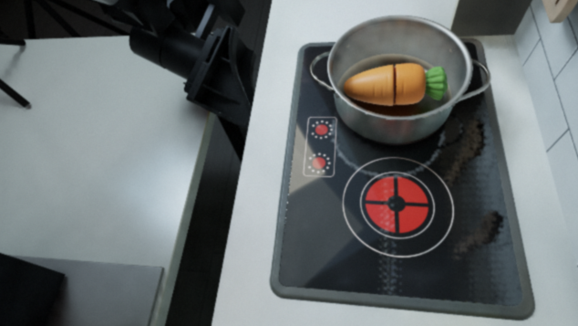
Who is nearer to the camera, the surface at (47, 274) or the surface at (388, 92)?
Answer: The surface at (388, 92).
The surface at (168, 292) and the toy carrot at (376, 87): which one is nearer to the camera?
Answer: The toy carrot at (376, 87).
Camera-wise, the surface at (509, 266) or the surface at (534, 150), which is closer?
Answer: The surface at (509, 266).
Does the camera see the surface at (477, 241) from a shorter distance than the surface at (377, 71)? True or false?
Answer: True.
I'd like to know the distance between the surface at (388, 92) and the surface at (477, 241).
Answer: About 14.4 cm.
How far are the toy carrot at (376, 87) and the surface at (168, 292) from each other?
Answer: About 33.6 cm.
